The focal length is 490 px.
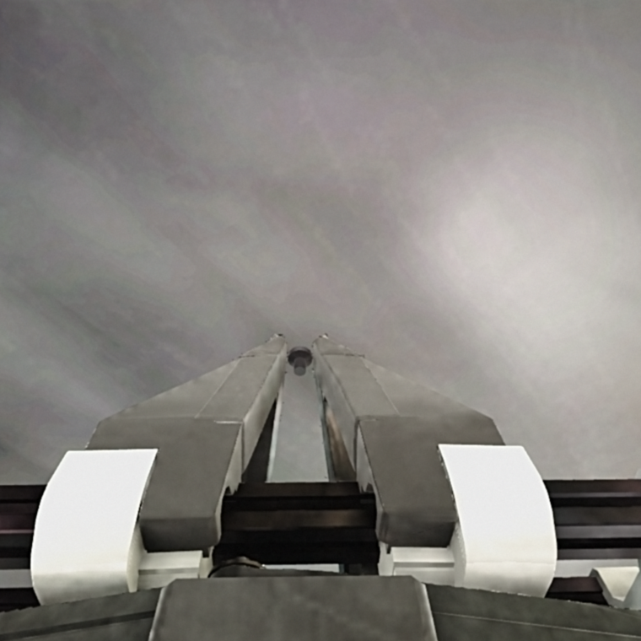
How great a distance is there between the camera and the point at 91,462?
7.8 cm

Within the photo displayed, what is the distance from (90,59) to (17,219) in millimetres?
71

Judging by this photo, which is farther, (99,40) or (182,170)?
(182,170)

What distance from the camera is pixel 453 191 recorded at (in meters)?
0.193

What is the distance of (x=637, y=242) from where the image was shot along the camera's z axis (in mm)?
210

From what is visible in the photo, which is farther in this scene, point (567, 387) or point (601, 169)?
point (567, 387)

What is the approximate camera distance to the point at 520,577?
68 millimetres

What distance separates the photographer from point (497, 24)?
0.160 meters

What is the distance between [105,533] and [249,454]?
3.1 cm

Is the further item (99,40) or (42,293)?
(42,293)

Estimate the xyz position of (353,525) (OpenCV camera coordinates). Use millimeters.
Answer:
(5, 34, 80)

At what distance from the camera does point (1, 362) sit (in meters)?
0.232

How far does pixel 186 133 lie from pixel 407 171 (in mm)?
83

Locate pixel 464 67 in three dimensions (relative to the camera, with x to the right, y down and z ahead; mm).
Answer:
(49, -86, 167)

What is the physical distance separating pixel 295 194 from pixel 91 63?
8.1cm

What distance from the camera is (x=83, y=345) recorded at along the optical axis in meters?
0.229

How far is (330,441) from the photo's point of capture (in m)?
0.129
